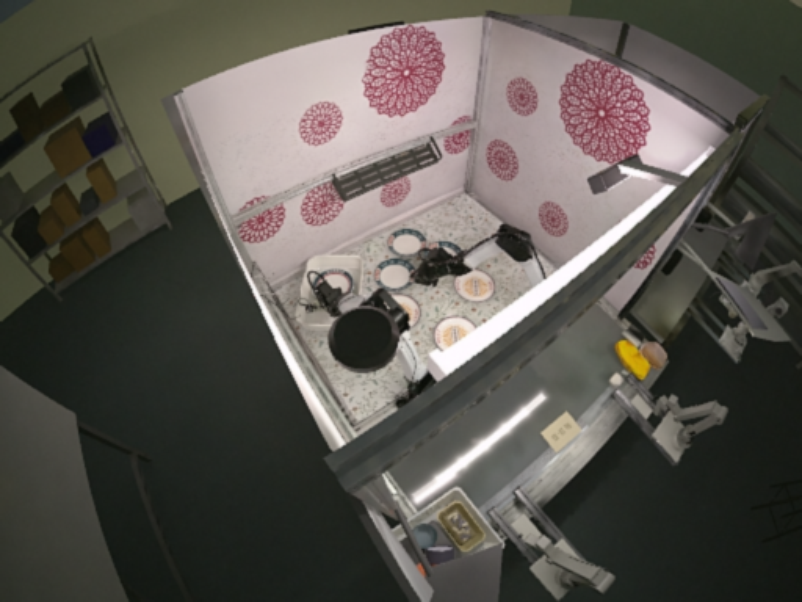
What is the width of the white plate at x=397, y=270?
The white plate at x=397, y=270: about 0.5 ft.
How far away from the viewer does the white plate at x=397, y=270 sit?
About 5.2 ft.
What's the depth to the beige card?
I'd estimate 3.8 ft.
